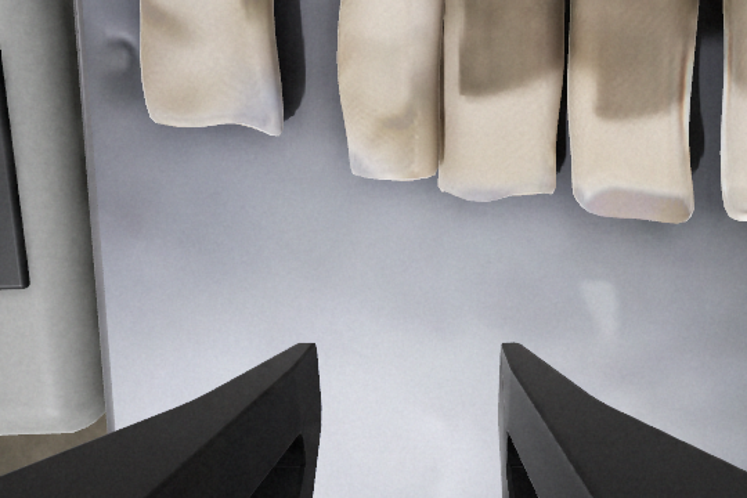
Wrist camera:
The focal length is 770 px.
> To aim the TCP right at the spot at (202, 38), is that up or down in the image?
For the jaws to point directly at the spot at (202, 38), the camera frame direction is up.
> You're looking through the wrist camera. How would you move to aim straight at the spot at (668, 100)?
To face the spot at (668, 100) head-on, the hand should translate 53 mm right and 26 mm up.
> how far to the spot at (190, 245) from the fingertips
Measured from the fingertips, the spot at (190, 245) is 94 mm away.
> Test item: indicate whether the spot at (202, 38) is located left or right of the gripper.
The lateral correction needed for the spot at (202, 38) is to the left.
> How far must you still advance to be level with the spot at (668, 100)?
The spot at (668, 100) lies ahead of the gripper tips, along the gripper axis, by 65 mm.
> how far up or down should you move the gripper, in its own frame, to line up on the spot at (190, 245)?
The TCP, moving up or down in the gripper's own frame to center on the spot at (190, 245), needs to go 12 mm down.
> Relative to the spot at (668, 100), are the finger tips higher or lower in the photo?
In the photo, the finger tips appear lower than the spot at (668, 100).
